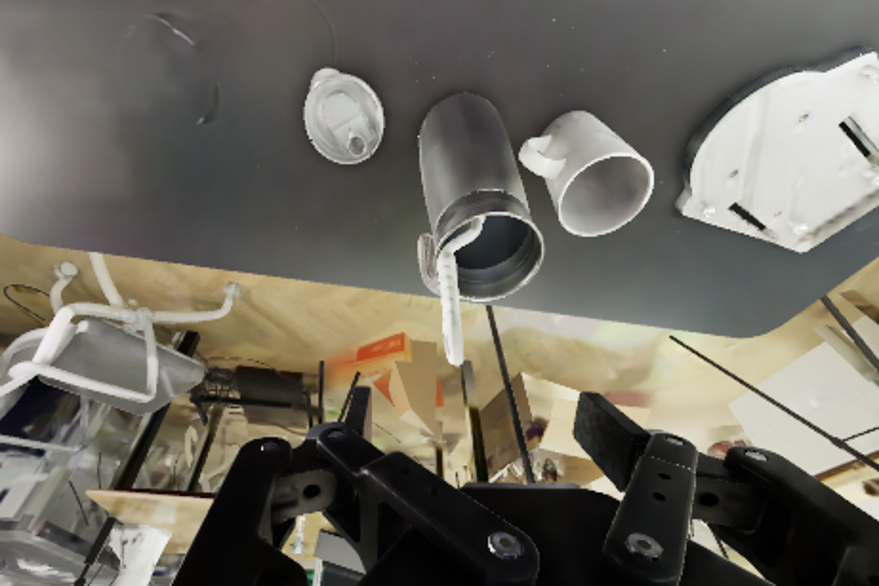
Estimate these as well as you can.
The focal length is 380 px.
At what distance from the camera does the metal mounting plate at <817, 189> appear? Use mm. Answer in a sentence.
The distance from the camera to the metal mounting plate at <817, 189> is 460mm.
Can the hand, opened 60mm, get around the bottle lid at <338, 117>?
No
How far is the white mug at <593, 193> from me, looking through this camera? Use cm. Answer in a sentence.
From the lens, the white mug at <593, 193> is about 42.2cm away.
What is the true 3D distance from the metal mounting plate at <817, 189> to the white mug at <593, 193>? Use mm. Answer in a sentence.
The direct distance between the metal mounting plate at <817, 189> and the white mug at <593, 193> works out to 295mm.
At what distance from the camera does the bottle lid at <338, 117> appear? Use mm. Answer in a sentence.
Measured from the camera, the bottle lid at <338, 117> is 413mm away.
